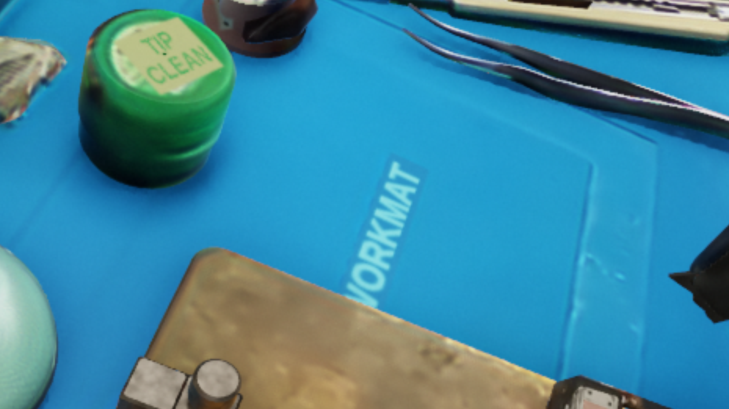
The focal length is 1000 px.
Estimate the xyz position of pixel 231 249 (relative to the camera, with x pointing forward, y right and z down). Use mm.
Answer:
(209, -28, 9)

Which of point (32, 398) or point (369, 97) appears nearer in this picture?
point (32, 398)

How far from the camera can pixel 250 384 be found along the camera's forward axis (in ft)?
0.609

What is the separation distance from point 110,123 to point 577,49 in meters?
0.153

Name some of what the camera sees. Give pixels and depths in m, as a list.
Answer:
- copper wire spool [253, 3]: 0.234 m
- green cylinder [185, 171]: 0.211 m
- black tweezers [594, 85]: 0.278 m

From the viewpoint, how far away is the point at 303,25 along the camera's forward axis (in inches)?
9.82

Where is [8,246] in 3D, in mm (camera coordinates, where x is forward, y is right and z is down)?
(193, -68, 8)

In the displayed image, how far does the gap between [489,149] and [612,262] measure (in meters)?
0.042

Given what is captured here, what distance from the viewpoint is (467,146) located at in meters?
0.253

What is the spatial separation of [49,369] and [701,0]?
23.9 centimetres

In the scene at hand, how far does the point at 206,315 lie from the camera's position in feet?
0.630

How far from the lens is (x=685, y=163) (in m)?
0.277

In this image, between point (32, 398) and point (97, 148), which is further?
point (97, 148)

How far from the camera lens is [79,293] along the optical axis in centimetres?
19.1

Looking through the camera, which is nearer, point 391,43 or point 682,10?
point 391,43

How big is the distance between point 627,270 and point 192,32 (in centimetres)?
11.7

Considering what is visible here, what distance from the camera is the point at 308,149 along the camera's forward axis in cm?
23.4

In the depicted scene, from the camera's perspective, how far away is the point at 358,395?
0.627 ft
